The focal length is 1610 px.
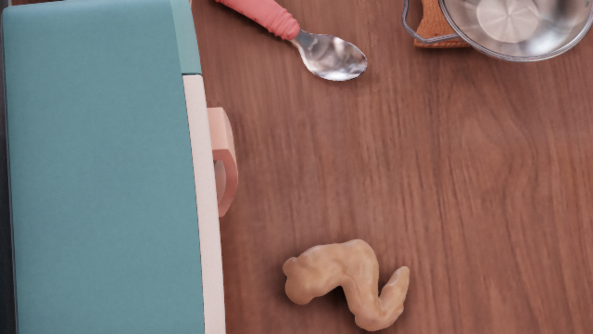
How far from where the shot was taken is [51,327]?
77.4cm

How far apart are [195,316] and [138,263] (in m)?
0.04

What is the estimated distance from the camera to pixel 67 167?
31.85 inches

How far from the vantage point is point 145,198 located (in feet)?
2.64

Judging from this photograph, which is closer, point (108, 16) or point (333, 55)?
point (108, 16)

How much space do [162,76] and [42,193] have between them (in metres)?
0.09

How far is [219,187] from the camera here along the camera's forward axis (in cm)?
92.0

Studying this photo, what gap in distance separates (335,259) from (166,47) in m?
0.18

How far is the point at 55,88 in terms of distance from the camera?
2.710 ft

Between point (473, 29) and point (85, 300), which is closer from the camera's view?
point (85, 300)

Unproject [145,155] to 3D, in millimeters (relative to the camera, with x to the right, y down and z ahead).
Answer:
(-76, -6, 815)

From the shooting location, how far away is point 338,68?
101.3 cm

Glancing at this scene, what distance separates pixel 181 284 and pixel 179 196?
0.05 m

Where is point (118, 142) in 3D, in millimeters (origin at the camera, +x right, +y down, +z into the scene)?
(-91, -12, 817)

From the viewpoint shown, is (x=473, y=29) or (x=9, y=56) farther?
(x=473, y=29)

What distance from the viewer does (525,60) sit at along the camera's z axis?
0.95 m

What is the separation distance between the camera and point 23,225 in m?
0.79
